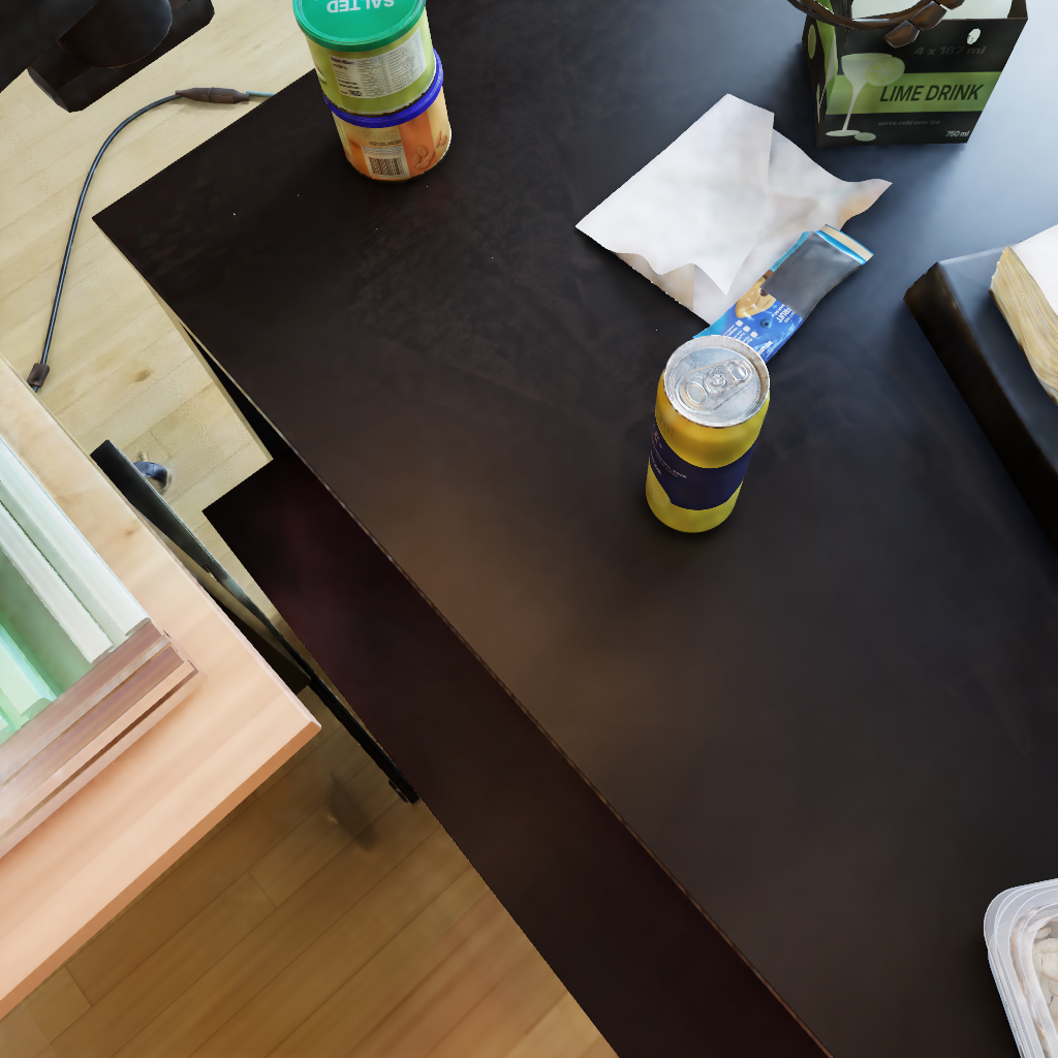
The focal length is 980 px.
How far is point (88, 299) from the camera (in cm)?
162.9
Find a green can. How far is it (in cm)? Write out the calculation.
Location: (355, 96)
Edges: (320, 85), (434, 57)
Size in the image = √((434 − 320)² + (85 − 57)²) = 117 px
Physical size ≈ 8.2 cm
Distance = focal length × physical size / size in the image = 980 × 8.2 / 117 = 68.7 cm
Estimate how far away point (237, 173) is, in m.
0.757
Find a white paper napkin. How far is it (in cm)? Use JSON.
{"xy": [673, 235], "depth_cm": 69.4}
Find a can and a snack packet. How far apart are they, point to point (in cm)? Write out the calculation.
Can: pixel (384, 155), depth ≈ 71.7 cm
Snack packet: pixel (803, 289), depth ≈ 67.2 cm
Difference across the image ≈ 31.3 cm
Depth difference = 71.7 − 67.2 = 4.5 cm
Total distance = √(difference across the image² + depth difference²) = √(31.3² + 4.5²) = 31.6 cm
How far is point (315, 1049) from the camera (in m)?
1.189
